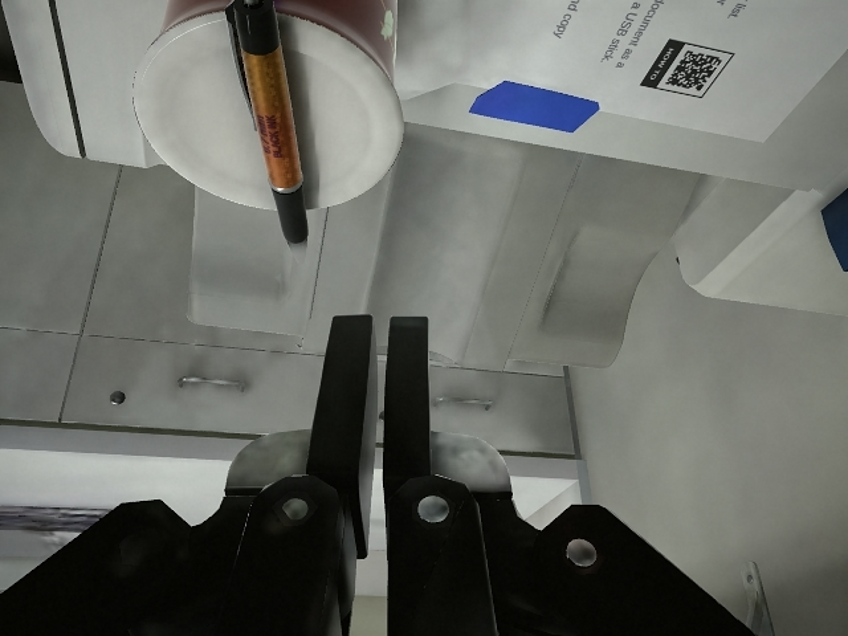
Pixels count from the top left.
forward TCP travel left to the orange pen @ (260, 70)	115 millimetres.
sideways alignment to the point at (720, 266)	Right by 214 millimetres.
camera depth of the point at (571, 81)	358 millimetres.
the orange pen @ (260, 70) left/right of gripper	Left.
